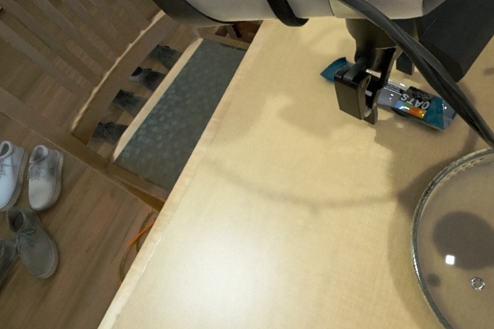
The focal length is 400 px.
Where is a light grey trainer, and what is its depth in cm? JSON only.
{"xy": [41, 178], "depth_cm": 144.7}
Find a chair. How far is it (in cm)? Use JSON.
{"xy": [170, 121], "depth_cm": 91.7}
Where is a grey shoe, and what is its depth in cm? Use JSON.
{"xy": [45, 263], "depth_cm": 130.7}
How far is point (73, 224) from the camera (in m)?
1.403
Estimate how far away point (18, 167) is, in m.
1.551
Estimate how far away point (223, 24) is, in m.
0.232
